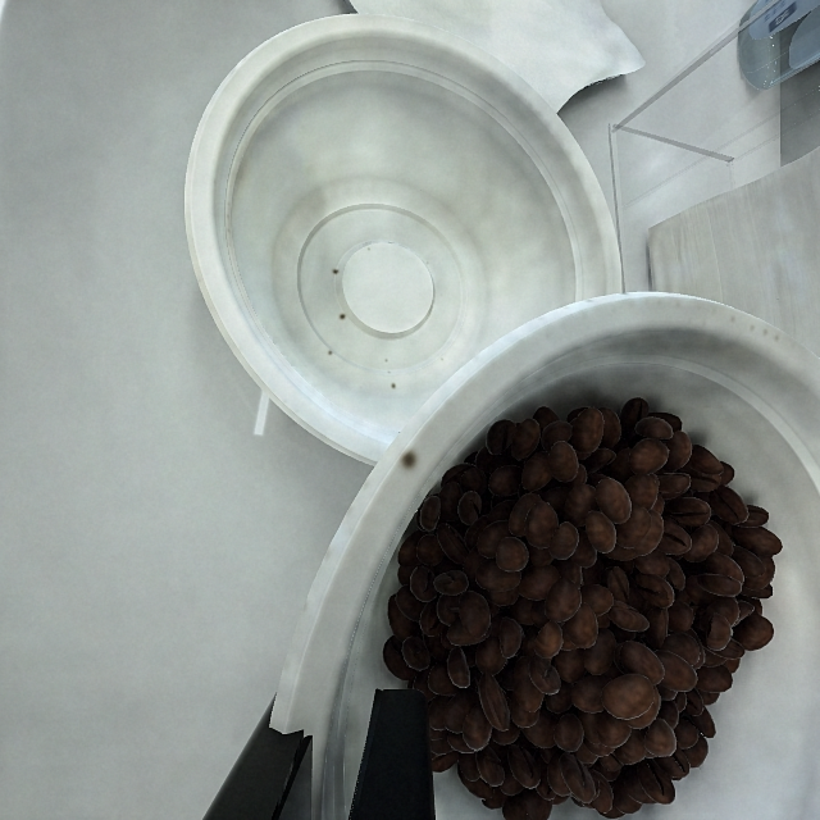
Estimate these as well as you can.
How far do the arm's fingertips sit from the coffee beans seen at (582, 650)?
The separation between the fingertips and the coffee beans seen at (582, 650) measures 2.6 in.
